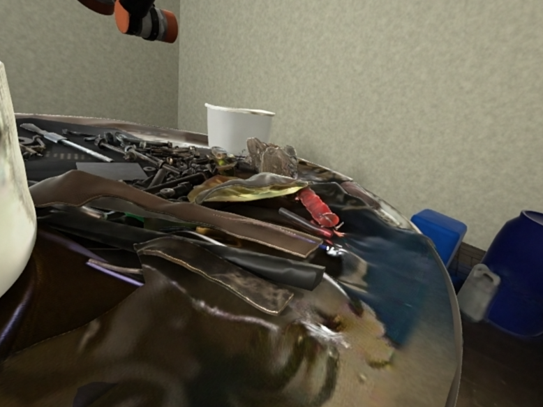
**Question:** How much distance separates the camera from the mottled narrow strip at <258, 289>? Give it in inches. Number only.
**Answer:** 6.0

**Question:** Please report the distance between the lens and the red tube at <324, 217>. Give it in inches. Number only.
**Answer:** 8.8

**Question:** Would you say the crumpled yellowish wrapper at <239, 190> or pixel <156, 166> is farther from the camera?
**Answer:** pixel <156, 166>

